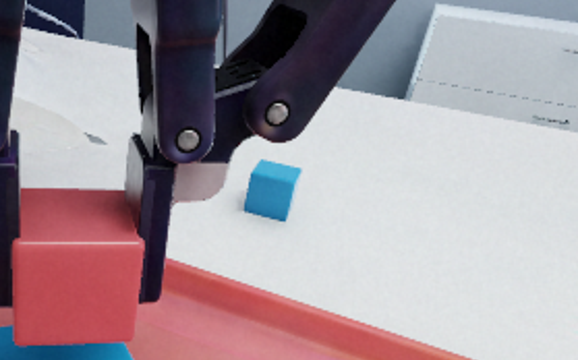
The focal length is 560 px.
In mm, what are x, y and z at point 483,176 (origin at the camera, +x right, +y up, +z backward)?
(156, -1, -542)

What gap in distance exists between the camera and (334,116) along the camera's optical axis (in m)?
0.641

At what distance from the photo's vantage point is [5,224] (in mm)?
108

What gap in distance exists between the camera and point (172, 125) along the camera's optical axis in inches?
4.43

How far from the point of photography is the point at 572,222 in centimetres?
48.0

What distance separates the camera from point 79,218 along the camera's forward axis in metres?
0.124

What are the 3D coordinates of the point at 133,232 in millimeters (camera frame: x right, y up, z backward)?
(-36, -12, -123)

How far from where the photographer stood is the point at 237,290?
266 mm

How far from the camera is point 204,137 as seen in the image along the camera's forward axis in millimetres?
116

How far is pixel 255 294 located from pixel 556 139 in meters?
0.532

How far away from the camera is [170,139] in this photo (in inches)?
4.47

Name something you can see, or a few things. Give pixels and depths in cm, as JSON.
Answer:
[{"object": "small red block", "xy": [52, 294], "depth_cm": 11.7}, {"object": "small blue block", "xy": [282, 187], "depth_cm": 37.0}]
